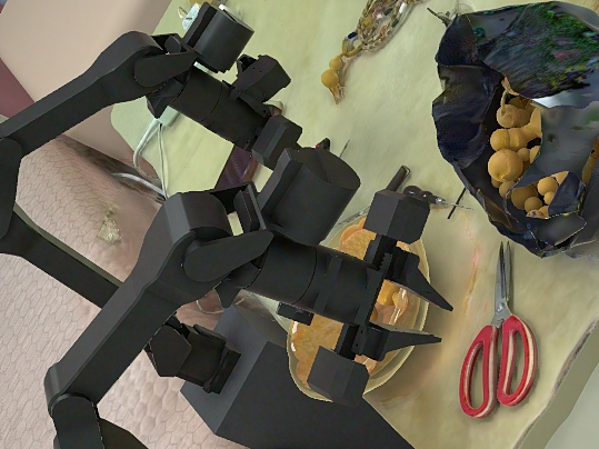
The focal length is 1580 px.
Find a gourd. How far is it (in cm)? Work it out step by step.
Location: (505, 160)
Endpoints: (505, 128), (505, 181)
Apparent span = 181 - 128 = 53 px
Physical span ≈ 5.6 cm
Distance from the camera = focal length · physical span / apparent span = 1580 · 5.6 / 53 = 166.9 cm
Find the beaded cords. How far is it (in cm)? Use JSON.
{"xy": [332, 83], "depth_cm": 208.7}
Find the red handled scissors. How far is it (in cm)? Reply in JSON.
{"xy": [508, 370], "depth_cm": 159.5}
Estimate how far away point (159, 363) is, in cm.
198.1
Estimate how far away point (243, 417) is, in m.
2.031
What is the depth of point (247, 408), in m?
2.029
